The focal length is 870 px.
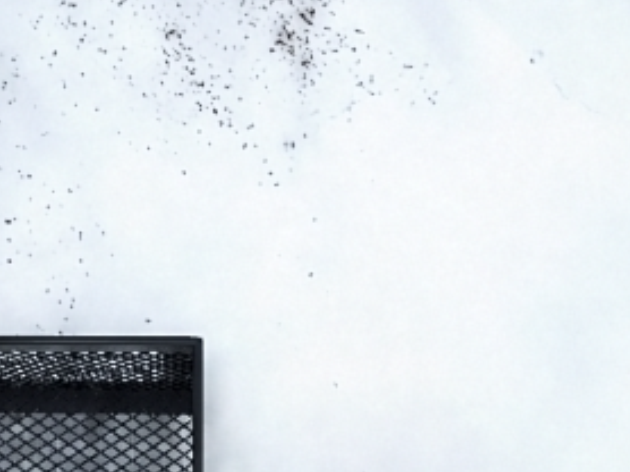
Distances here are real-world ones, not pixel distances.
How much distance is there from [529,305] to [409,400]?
1.93 inches

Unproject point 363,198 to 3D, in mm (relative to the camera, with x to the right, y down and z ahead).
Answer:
(15, -11, 286)

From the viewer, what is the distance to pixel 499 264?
0.283 metres

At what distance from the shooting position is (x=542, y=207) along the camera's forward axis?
29.3 cm

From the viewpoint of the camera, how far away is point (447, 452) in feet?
0.843

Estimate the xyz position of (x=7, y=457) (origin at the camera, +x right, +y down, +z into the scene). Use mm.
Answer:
(-88, 63, 238)

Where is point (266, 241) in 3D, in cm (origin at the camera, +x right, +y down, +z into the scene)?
(-1.6, 0.2, 27.6)

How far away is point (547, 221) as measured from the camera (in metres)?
0.292

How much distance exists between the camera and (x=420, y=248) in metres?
0.282

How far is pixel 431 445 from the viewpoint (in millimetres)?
257

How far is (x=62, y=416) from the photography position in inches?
9.63

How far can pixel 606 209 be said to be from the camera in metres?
0.296

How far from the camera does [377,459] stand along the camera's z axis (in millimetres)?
253
